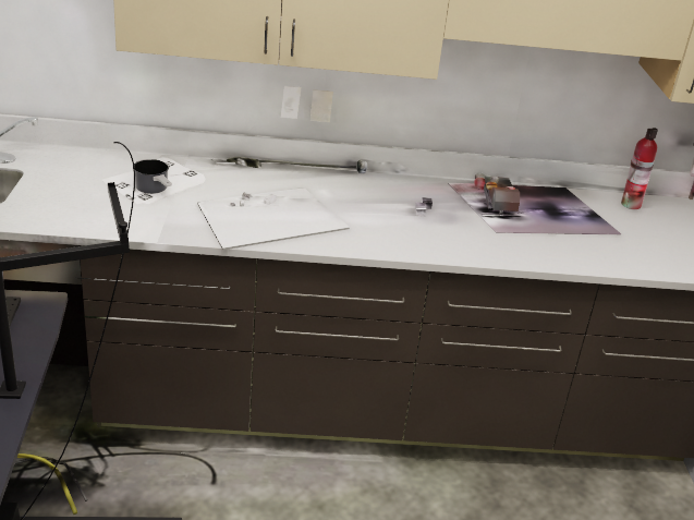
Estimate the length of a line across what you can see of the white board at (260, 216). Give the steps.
Physical span: about 40.7 cm
Edge pixels: (209, 225), (325, 206)
Span in pixels = sqrt((325 - 209)^2 + (225 - 206)^2) = 118 px
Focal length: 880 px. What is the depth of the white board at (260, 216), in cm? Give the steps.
Depth = focal length * physical span / span in pixels = 880 * 40.7 / 118 = 303.5 cm
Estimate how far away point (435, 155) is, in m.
3.215
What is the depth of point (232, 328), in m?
2.864
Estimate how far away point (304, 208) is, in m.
2.930
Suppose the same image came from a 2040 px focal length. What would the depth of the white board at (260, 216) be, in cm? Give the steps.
Depth = focal length * physical span / span in pixels = 2040 * 40.7 / 118 = 703.6 cm
